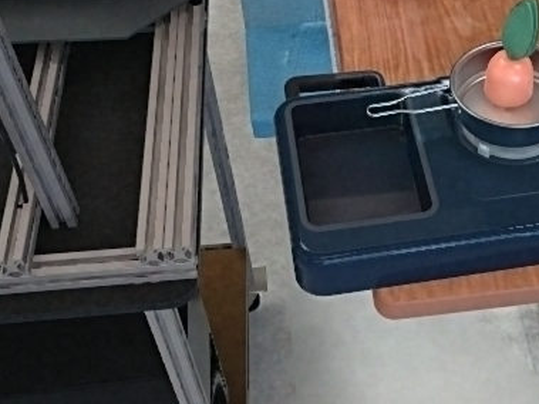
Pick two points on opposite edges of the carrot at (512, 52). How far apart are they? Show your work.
True span: about 8.5 cm
Edge pixels: (505, 106), (520, 0)
Span in the image = sqrt((520 - 505)^2 + (106 - 0)^2) = 107 px
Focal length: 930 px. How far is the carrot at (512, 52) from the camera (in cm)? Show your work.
Distance from the camera = focal length * true span / span in the image = 930 * 8.5 / 107 = 73.9 cm
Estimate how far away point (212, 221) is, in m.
1.629
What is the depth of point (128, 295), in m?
0.699
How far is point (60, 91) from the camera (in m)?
0.801
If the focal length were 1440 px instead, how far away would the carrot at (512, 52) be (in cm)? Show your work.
Distance from the camera = focal length * true span / span in the image = 1440 * 8.5 / 107 = 114.4 cm
